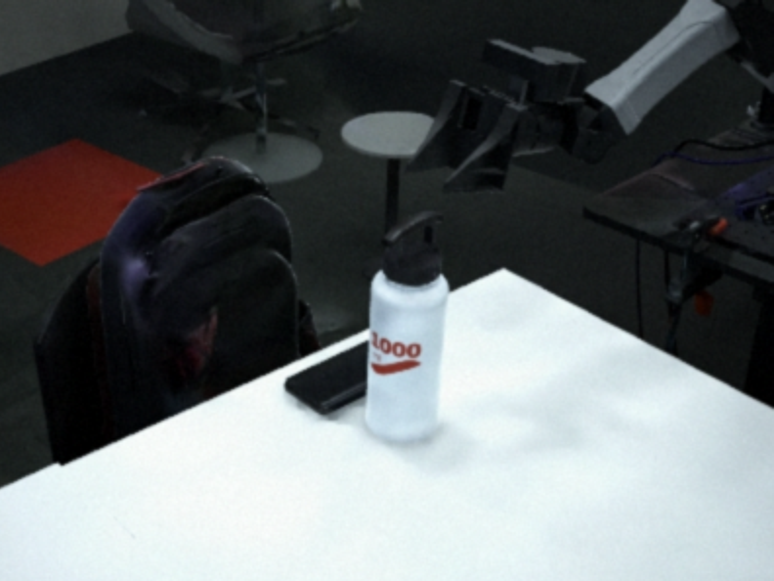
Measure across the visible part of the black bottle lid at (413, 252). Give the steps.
Real size ≈ 7.9 cm
Endpoints: (413, 215), (413, 285)
Size in pixels = 285 - 215 = 70 px
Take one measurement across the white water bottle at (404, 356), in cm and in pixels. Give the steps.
Real size ≈ 8.7 cm
Endpoints: (369, 354), (443, 359)
Size in pixels = √((443 - 369)² + (359 - 354)²) = 74 px
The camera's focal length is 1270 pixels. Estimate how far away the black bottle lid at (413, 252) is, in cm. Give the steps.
Distance from the camera = focal length · real size / size in pixels = 1270 · 7.9 / 70 = 143.3 cm
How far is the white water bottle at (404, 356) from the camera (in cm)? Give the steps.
Distance from the camera = focal length · real size / size in pixels = 1270 · 8.7 / 74 = 149.3 cm
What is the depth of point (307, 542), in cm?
139.1
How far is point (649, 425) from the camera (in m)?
1.568
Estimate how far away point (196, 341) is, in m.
1.644
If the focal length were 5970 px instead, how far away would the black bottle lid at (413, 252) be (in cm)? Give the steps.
Distance from the camera = focal length · real size / size in pixels = 5970 · 7.9 / 70 = 673.8 cm
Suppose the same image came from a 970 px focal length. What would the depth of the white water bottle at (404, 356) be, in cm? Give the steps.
Distance from the camera = focal length · real size / size in pixels = 970 · 8.7 / 74 = 114.0 cm
